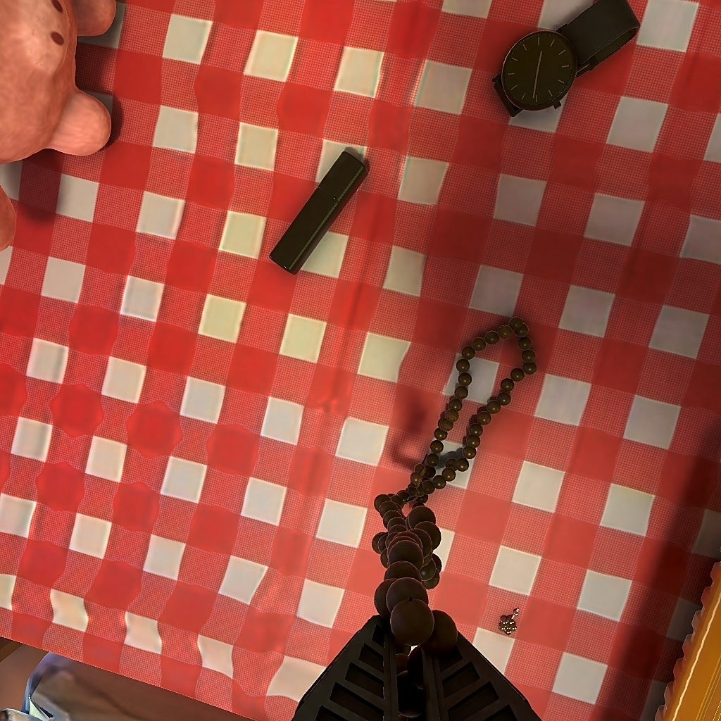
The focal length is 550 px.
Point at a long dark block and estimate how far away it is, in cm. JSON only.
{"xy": [344, 170], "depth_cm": 30.7}
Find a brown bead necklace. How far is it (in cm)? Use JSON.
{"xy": [402, 583], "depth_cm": 10.4}
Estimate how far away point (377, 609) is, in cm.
10.9
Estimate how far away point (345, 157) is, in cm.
30.7
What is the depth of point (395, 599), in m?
0.10
